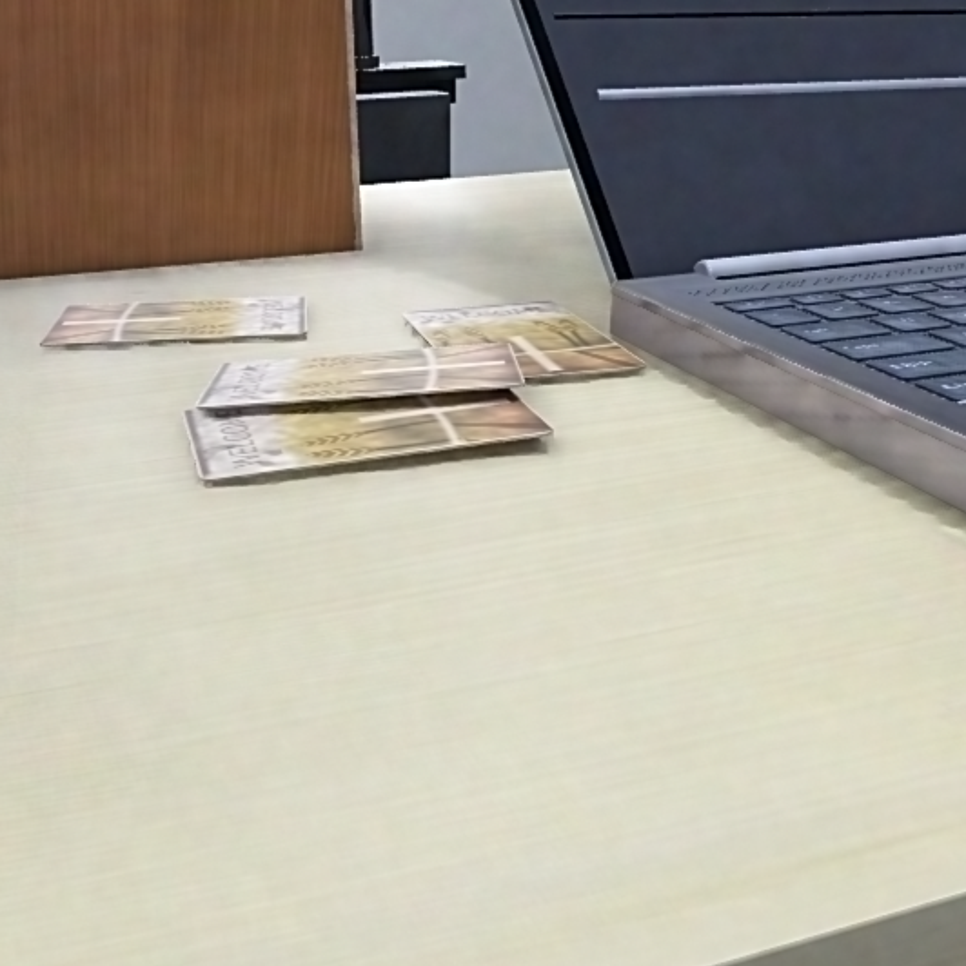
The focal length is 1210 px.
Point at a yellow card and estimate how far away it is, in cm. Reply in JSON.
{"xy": [236, 311], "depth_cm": 41.5}
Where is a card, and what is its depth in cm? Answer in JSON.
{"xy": [549, 349], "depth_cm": 36.1}
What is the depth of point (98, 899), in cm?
15.2
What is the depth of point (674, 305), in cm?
34.6
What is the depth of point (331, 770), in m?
0.175
